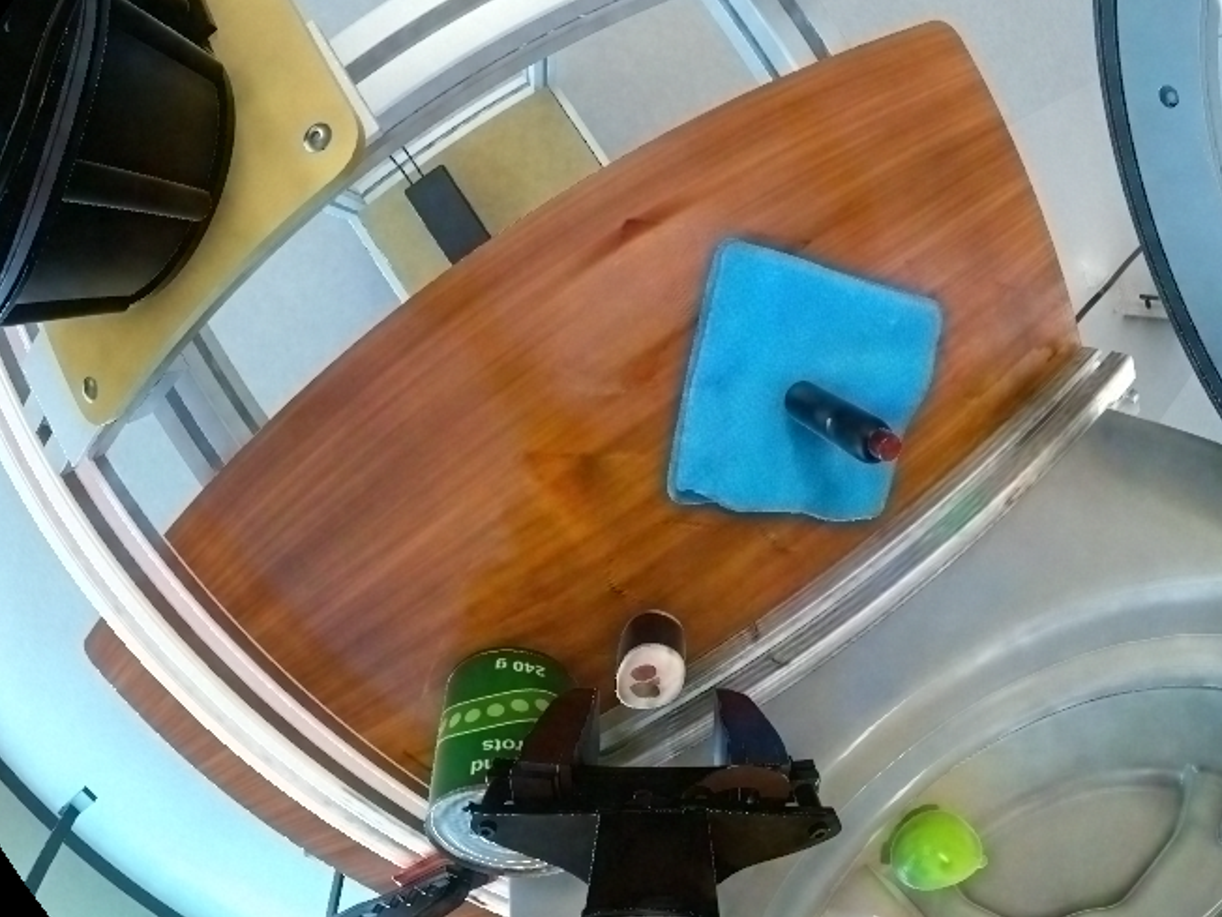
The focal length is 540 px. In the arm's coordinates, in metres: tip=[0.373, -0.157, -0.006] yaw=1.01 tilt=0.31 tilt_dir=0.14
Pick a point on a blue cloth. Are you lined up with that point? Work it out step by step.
Blue cloth: pixel (743, 420)
Where the gripper would land: (644, 673)
Gap right in the picture ≈ 0.045 m
Gap up in the picture ≈ 0.096 m
Picture right, in the arm's axes = (cos(yaw), sin(yaw)) = (cos(1.01), sin(1.01)) = (0.532, 0.847)
Picture up, in the arm's axes = (-sin(yaw), cos(yaw)) = (-0.847, 0.532)
Move = gap right * picture right + gap up * picture up = 0.045 * (0.532, 0.847) + 0.096 * (-0.847, 0.532) = (-0.057, 0.089) m
Goal = tip + move = (0.373, -0.157) + (-0.057, 0.089) = (0.316, -0.068) m
Distance to move = sqrt((-0.057)^2 + 0.089^2) = 0.106 m
Lined up (within 0.02 m)? 0.106 >= 0.02, so no
